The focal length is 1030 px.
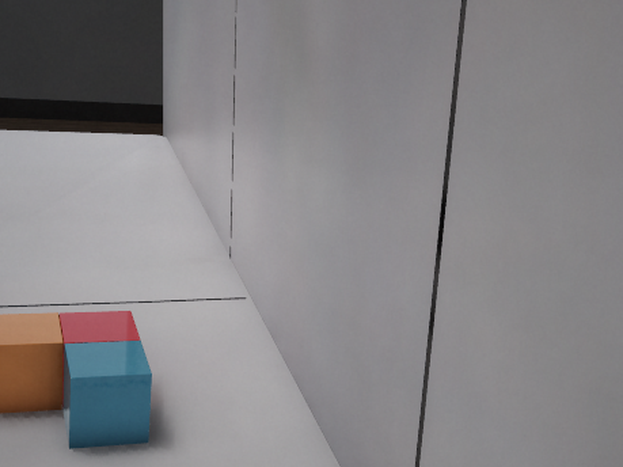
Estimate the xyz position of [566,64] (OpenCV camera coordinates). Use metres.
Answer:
(0.073, -0.048, 0.291)

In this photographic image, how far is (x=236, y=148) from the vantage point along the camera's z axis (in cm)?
76.3

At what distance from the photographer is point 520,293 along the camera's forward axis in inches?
12.80

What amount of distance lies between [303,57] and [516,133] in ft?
0.870

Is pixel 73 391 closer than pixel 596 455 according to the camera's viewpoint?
No

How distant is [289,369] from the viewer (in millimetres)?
631

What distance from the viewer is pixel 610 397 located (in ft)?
0.904

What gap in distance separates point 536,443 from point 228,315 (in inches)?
15.82

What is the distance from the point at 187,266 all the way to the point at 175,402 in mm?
212

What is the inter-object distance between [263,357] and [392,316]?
0.214 meters

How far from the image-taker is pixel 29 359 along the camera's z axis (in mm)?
545

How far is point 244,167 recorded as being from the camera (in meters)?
0.738

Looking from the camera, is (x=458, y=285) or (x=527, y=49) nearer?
(x=527, y=49)

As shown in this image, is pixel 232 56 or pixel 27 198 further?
pixel 27 198

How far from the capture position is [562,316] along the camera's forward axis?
0.299 m

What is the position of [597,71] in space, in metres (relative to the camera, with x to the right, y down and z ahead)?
(0.077, -0.044, 0.275)

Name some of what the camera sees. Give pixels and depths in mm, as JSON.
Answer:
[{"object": "red block", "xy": [71, 329], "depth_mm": 564}]

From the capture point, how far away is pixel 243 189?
74.6 centimetres
